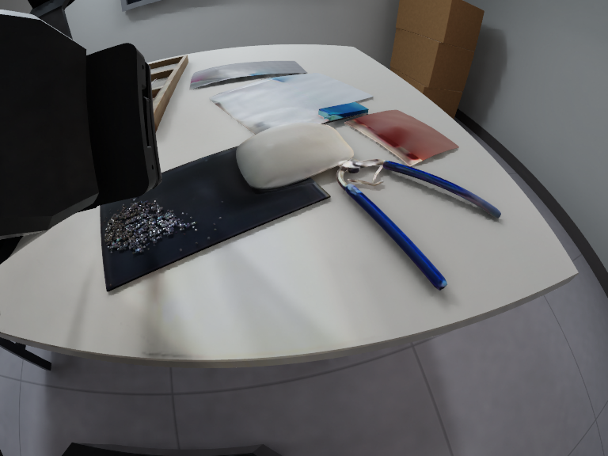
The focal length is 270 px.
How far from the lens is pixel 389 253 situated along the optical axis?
17.2cm

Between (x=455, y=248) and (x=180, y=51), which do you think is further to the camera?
(x=180, y=51)

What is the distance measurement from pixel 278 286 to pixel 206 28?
2.05 metres

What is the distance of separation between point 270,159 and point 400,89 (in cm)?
33.5

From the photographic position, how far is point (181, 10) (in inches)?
49.81

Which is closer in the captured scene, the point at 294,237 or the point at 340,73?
the point at 294,237

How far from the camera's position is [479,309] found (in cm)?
14.3

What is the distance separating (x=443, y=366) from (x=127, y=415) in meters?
1.06

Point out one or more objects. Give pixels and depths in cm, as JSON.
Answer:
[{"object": "white plastic bag", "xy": [309, 91], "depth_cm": 35.7}, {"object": "flat red packet", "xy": [393, 135], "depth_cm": 26.7}, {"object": "black board", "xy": [241, 201], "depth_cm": 19.6}, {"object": "grey plastic bag", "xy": [248, 70], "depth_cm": 41.6}, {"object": "small blue block", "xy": [355, 110], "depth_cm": 30.2}]

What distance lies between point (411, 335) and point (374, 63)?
1.983 ft

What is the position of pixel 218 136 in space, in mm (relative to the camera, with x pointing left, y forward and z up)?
(93, 267, 99)

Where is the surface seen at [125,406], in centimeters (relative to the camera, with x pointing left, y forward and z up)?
(57.9, 58.4, -57.9)

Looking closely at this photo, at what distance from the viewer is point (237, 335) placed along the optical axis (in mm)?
133

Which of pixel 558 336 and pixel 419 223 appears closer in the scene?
pixel 419 223

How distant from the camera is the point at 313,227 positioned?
0.18 meters

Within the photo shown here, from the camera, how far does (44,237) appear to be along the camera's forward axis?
0.544ft

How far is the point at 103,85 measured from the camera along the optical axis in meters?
0.07

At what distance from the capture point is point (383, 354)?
0.77m
